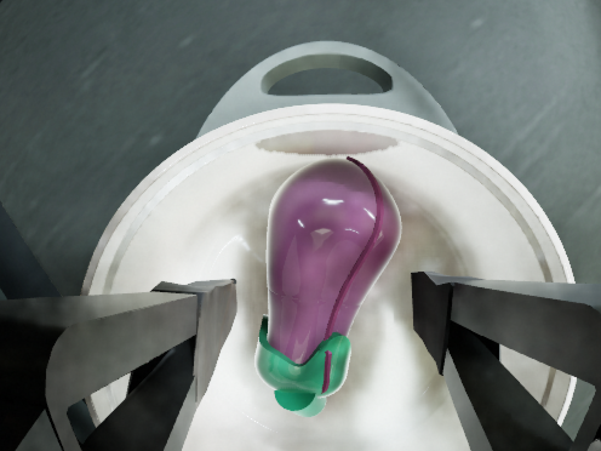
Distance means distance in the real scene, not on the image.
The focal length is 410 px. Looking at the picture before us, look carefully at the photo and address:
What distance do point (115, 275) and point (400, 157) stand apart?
2.92 inches

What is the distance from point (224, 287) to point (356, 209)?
3.9 cm

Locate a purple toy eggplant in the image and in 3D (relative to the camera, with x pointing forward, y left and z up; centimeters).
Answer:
(341, 227), at (9.9, -1.0, 0.0)

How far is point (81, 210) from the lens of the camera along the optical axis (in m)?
0.141

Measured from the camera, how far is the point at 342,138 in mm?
92

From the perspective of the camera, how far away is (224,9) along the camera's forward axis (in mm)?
134

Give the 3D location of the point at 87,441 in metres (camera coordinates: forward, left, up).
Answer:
(0.065, 0.042, -0.042)

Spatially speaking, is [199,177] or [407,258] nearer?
[199,177]

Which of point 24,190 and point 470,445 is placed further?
point 24,190

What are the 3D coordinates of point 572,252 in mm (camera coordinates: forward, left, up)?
(132, -103, -11)

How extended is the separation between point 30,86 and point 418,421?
7.88 inches

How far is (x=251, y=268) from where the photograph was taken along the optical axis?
0.444 ft

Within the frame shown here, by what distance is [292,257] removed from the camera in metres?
0.101

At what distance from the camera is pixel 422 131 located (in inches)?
3.05

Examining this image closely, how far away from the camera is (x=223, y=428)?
12.9 centimetres

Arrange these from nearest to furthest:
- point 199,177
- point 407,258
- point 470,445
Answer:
point 470,445 < point 199,177 < point 407,258

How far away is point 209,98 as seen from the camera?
5.35 inches

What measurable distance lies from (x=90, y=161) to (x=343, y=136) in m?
0.102
